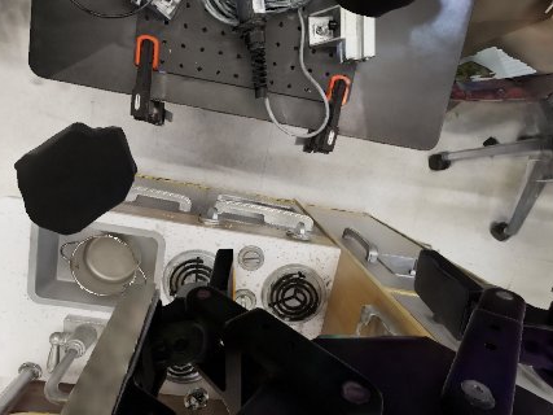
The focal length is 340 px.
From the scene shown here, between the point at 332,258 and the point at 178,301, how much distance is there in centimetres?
61.4

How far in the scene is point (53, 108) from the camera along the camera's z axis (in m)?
1.088

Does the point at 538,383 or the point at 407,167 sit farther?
the point at 407,167

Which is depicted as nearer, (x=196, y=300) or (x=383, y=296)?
(x=196, y=300)

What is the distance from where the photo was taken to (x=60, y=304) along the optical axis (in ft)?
2.140

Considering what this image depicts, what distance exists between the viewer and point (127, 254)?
71.8 centimetres

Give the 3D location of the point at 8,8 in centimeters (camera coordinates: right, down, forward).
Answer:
(-84.0, -62.3, 101.3)

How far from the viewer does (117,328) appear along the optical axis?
86 millimetres

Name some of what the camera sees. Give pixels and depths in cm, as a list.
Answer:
- tap spout (67, 359): 57.1 cm
- enabling switch (255, 9): 41.4 cm
- silver pot (95, 270): 71.3 cm
- grey cable (281, 3): 43.4 cm

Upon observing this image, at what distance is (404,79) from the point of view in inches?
20.05

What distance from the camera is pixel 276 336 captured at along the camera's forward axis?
85 mm

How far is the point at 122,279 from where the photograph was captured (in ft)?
2.373

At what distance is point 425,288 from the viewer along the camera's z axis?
0.153m

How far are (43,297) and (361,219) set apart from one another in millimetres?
898

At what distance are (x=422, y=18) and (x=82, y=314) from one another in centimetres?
79.1

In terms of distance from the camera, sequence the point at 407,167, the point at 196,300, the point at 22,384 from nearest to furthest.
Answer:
the point at 196,300 < the point at 22,384 < the point at 407,167

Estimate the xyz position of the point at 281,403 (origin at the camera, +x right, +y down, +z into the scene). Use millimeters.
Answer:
(1, 43, 74)

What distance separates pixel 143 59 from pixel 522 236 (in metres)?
1.535
